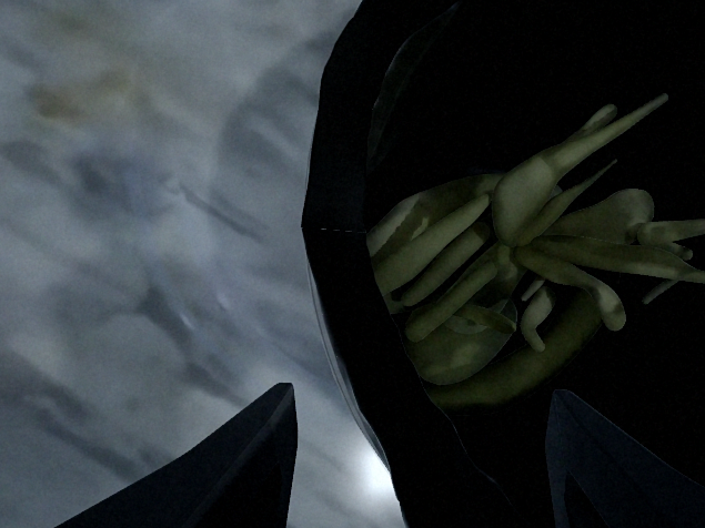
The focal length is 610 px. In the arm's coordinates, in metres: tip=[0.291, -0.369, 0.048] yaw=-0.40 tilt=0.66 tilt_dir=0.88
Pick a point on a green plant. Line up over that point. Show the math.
Green plant: pixel (462, 293)
Going straight down, the gripper lands at: (384, 397)
Offset right in the picture ≈ 0.074 m
Offset up in the picture ≈ 0.045 m
Picture right, in the arm's axes = (cos(yaw), sin(yaw)) = (cos(-0.40), sin(-0.40)) = (0.921, -0.389)
Picture up, in the arm's axes = (-sin(yaw), cos(yaw)) = (0.389, 0.921)
Move = offset right · picture right + offset up · picture up = 0.074 · (0.921, -0.389) + 0.045 · (0.389, 0.921) = (0.086, 0.013) m
Goal = tip + move = (0.291, -0.369) + (0.086, 0.013) = (0.377, -0.356) m
Distance to move = √(0.086² + 0.013²) = 0.087 m
Lined up before moving (within 0.02 m)? 0.087 ≥ 0.02, so no
